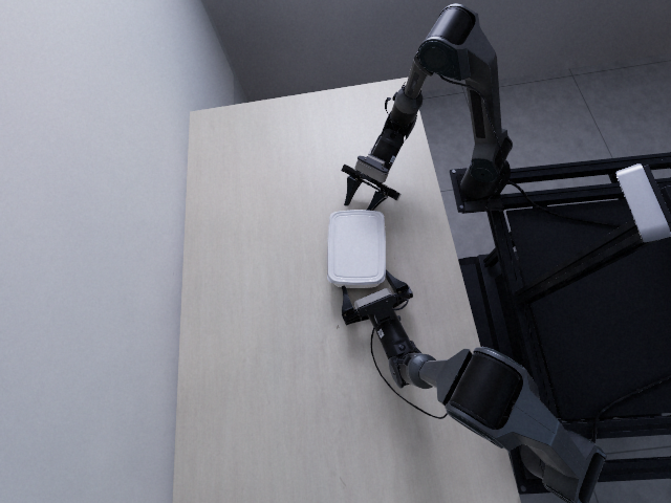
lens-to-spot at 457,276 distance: 33.1 inches.
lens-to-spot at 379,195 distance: 33.4 inches.
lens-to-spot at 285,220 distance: 36.8 inches.
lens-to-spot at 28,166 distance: 19.7 inches.
